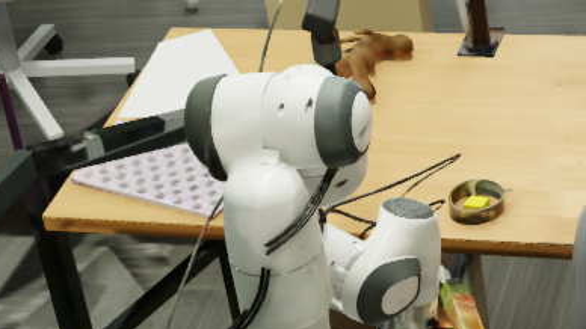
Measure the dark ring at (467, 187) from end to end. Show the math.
True span ≈ 8.2 cm
Endpoints: (448, 202), (504, 202)
Apparent span = 504 - 448 = 56 px
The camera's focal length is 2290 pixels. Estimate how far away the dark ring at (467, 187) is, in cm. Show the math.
Depth = focal length · true span / apparent span = 2290 · 8.2 / 56 = 335.3 cm
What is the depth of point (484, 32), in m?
3.818
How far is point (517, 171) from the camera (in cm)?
350.5
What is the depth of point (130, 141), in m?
3.116
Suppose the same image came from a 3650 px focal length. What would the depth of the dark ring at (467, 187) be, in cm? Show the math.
Depth = focal length · true span / apparent span = 3650 · 8.2 / 56 = 534.5 cm
